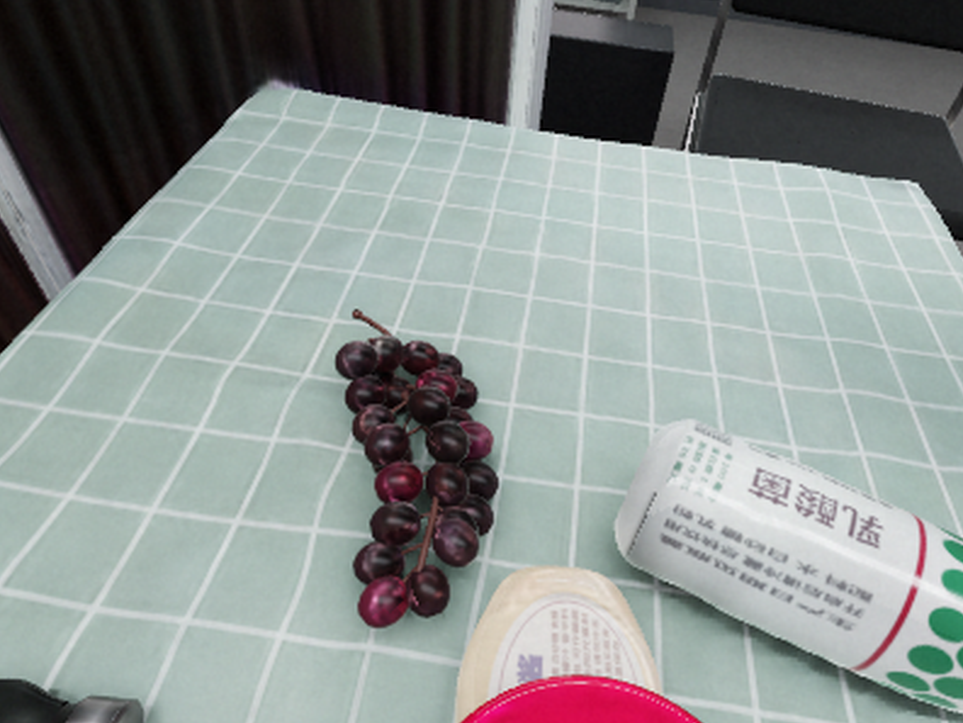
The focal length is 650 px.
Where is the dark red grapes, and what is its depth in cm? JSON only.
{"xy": [390, 597], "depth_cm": 25.8}
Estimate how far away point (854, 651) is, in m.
0.239
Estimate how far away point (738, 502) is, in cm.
24.5
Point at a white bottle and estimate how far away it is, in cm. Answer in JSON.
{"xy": [918, 600], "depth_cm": 22.9}
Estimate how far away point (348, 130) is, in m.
0.549
